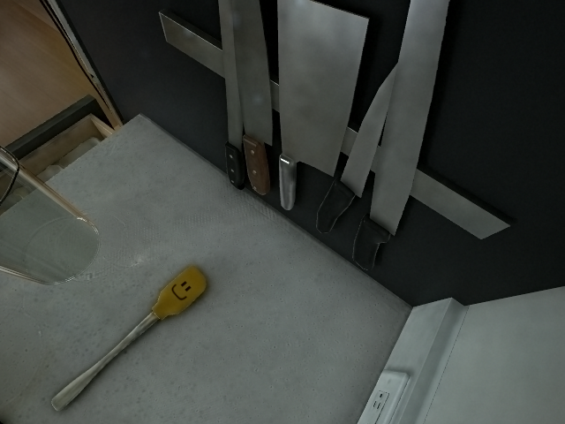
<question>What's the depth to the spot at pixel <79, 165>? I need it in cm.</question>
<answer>52.4 centimeters</answer>
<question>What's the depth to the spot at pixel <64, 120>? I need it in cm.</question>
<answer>62.6 centimeters</answer>
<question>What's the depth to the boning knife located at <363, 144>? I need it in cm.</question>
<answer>26.9 centimeters</answer>
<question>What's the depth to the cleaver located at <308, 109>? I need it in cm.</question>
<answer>27.7 centimeters</answer>
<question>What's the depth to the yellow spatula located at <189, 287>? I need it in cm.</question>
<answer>43.9 centimeters</answer>
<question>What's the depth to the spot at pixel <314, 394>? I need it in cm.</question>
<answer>41.1 centimeters</answer>
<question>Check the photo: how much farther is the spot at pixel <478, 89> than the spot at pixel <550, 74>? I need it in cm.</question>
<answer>2.7 centimeters</answer>
